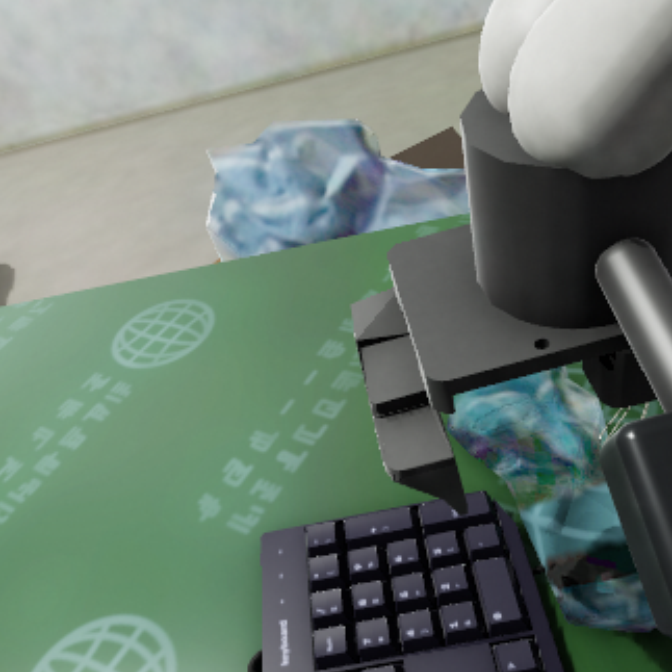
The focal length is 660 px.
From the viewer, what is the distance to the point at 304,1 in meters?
1.932

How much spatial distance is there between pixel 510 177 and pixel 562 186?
12mm

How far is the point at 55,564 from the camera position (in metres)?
0.385

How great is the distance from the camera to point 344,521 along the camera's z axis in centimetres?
33.0

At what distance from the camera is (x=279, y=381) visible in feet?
1.497

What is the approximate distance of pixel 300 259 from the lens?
1.845 feet

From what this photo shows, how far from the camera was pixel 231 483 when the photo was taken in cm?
39.8

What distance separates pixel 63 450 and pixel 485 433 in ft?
0.939

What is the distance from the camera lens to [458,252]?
205 millimetres

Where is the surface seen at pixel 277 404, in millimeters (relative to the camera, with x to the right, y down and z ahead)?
(-38, 48, 440)

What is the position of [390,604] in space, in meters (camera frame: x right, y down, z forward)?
(0.026, 0.127, 0.296)

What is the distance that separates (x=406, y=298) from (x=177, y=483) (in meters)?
0.266

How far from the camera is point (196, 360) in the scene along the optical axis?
0.495 meters

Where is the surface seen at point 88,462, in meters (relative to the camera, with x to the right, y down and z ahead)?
(-0.163, 0.087, 0.443)

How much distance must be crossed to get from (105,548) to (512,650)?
0.798ft

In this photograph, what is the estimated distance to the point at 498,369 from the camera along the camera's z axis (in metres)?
0.166
